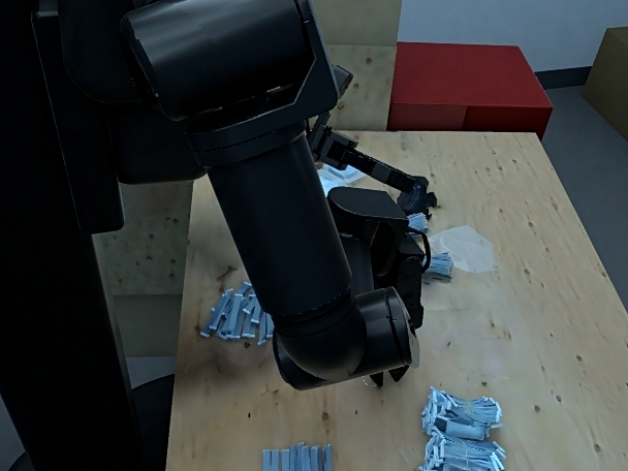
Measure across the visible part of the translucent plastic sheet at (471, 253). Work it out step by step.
Physical size ≈ 12.4 cm
Edges: (442, 231), (494, 270)
Size in the image = √((494 - 442)² + (270 - 231)²) = 65 px
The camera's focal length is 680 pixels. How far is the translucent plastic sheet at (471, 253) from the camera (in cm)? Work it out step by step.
Distance from the camera = focal length × physical size / size in the image = 680 × 12.4 / 65 = 129.7 cm
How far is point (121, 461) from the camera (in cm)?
115.0
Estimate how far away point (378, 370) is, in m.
0.65
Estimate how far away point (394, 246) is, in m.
0.89
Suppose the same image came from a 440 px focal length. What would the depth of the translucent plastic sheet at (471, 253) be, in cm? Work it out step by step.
Distance from the camera = focal length × physical size / size in the image = 440 × 12.4 / 65 = 83.9 cm
